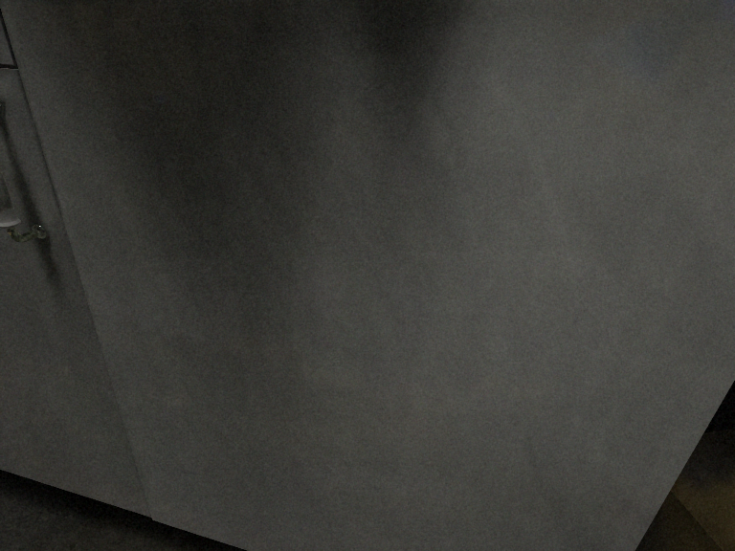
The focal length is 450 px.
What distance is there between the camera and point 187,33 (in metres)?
0.329

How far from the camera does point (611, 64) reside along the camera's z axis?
0.272 meters

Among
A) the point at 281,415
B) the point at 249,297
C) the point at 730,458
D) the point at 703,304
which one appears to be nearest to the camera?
the point at 703,304

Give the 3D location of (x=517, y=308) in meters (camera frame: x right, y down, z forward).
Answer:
(0.121, 0.027, 0.363)

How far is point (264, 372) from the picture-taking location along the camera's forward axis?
0.472m

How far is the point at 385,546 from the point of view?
1.833 ft

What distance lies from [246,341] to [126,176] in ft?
0.621

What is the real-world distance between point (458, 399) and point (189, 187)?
30.8 cm

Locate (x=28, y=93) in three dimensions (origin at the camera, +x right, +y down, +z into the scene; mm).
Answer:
(-292, -157, 388)

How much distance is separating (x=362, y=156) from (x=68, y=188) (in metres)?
0.292

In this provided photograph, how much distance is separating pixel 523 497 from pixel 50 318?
562 millimetres

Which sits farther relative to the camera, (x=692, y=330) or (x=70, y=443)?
(x=70, y=443)

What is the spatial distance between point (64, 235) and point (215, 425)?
26.4 cm

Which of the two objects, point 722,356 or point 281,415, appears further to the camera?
point 281,415

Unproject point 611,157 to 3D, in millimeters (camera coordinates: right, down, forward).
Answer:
(160, -77, 295)

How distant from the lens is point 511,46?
0.922 feet

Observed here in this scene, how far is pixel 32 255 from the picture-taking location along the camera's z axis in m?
0.484

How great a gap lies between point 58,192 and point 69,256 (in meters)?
0.073

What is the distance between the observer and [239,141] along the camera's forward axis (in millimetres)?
358

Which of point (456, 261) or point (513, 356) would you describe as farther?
point (513, 356)

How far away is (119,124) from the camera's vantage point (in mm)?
380

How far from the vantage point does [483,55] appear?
0.287m

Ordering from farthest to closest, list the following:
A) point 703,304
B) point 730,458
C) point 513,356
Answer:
point 730,458, point 513,356, point 703,304
